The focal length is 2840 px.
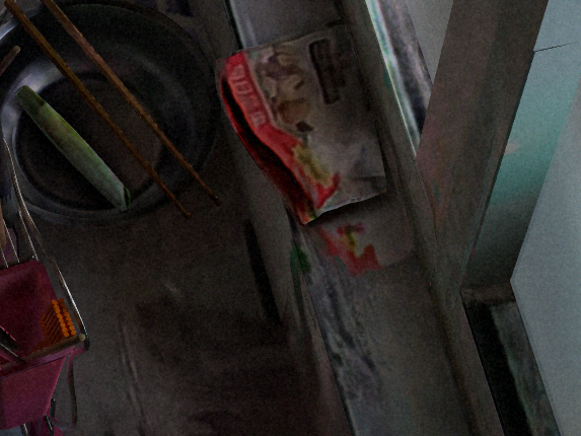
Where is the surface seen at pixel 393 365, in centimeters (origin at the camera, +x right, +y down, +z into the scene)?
(7.5, 10.7, 206.8)

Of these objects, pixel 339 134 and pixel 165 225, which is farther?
pixel 165 225

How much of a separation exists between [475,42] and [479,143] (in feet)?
0.221

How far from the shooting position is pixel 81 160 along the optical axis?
226.9cm

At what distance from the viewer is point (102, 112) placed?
88.03 inches

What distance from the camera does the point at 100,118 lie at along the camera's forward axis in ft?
7.337

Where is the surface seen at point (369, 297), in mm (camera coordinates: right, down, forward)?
(58, 59, 2089)

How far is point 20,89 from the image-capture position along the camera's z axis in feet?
7.520

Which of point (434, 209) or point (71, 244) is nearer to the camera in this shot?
point (434, 209)

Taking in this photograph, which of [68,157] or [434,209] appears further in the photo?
[68,157]

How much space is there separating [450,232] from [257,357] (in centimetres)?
33.1

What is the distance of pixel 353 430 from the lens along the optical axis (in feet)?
6.708

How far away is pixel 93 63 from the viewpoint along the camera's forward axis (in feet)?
7.407

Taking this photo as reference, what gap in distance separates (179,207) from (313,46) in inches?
6.55

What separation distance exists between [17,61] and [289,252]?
0.314 metres

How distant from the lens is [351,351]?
2070 millimetres

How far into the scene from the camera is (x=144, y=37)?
230.2 cm

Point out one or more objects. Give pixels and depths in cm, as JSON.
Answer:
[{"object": "packet", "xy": [297, 131], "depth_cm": 212.8}, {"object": "green onion stalk", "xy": [45, 121], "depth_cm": 228.2}, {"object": "chopstick", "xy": [88, 49], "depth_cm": 225.7}]
